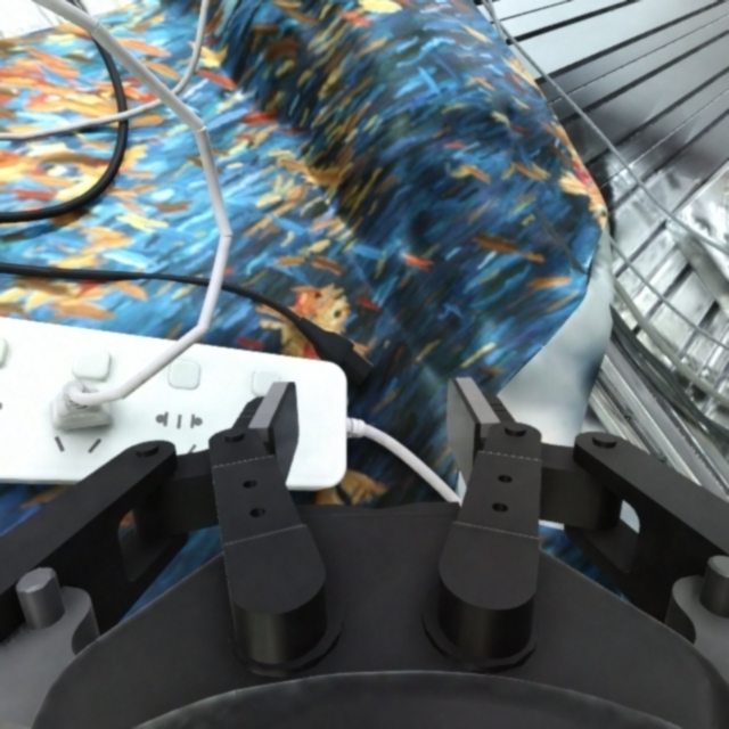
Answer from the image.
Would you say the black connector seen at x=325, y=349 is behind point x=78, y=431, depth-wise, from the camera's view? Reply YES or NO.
YES

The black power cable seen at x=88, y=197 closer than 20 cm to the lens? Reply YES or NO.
NO

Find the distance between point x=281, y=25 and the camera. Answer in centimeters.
32.5 cm

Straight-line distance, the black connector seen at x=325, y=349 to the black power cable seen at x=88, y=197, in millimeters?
161 mm

